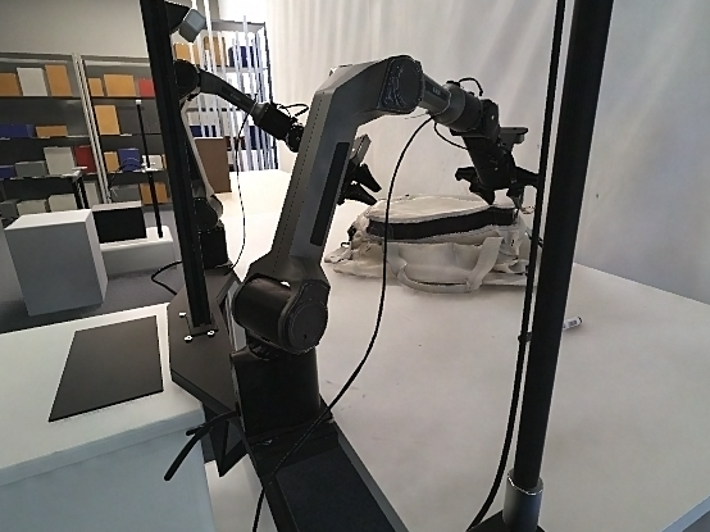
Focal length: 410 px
[request] what is distance of the spot at pixel (267, 414) to the camera
(in mm)
[reply] 436mm, roughly.
[request] Please report the distance between the lens and the spot at pixel (492, 436). (in mm)
[reply] The depth is 465mm.
[request] Estimate the true distance between the spot at pixel (107, 505) and the spot at pixel (492, 436). (in mm)
[reply] 491mm
[request] So how far away from us is the spot at pixel (107, 505) in this picture in mm?
[reply] It's about 531mm away.
[request] From where the camera stands, is the spot at pixel (472, 495) or the spot at pixel (658, 348) closer?
[reply] Pretty sure it's the spot at pixel (472, 495).
[request] What's the distance to the spot at pixel (481, 504) from the camera position in mm?
[reply] The spot at pixel (481, 504) sits about 385mm away.
[request] Along the viewing direction, how far away is the spot at pixel (682, 522) in mm?
[reply] Close to 376mm.
